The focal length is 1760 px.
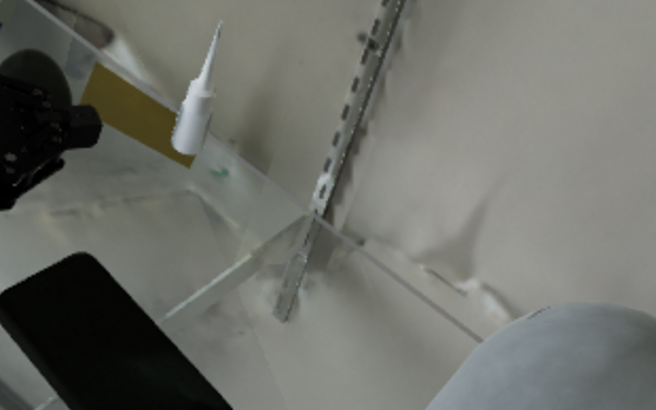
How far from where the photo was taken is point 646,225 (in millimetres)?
1100

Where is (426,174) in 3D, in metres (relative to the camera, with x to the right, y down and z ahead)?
(0.067, -0.021, 1.191)

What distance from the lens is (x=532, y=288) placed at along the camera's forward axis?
118.1 centimetres

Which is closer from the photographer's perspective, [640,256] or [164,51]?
[640,256]

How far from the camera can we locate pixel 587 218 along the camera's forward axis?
112.6cm

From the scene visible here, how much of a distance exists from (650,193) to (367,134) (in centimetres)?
21.4

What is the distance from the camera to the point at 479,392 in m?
0.425

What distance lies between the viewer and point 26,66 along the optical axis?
1.242 metres

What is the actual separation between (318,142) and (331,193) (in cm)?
3.8

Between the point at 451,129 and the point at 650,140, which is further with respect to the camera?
the point at 451,129

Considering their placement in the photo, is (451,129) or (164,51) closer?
(451,129)

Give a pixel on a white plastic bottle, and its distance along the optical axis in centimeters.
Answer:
(189, 127), 124.1 centimeters

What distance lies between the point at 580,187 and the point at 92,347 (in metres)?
0.324

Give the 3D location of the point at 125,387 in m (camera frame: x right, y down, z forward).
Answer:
(-0.124, 0.113, 1.082)

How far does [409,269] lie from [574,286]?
0.134 m

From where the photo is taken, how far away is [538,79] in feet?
3.604

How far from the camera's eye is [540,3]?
1071mm

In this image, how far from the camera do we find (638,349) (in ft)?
1.373
